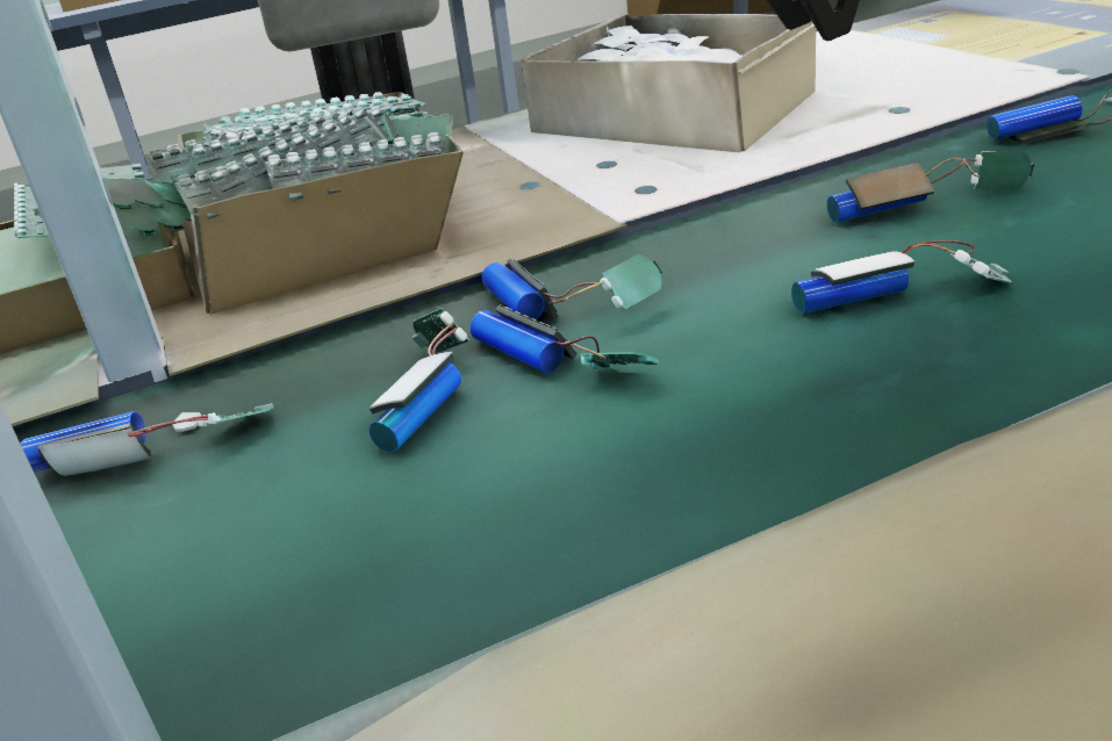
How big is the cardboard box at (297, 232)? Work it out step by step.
True span ≈ 19.3 cm
Edge pixels: (193, 262), (452, 190)
Span in the image = sqrt((452 - 193)^2 + (262 - 190)^2) = 269 px
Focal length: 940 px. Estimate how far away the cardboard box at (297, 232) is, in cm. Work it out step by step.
Distance = focal length * true span / span in the image = 940 * 19.3 / 269 = 67.4 cm
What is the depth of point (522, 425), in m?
0.521
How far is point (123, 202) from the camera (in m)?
0.680
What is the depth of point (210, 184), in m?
0.668
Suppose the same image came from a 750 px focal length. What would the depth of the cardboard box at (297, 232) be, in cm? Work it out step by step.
Distance = focal length * true span / span in the image = 750 * 19.3 / 269 = 53.8 cm
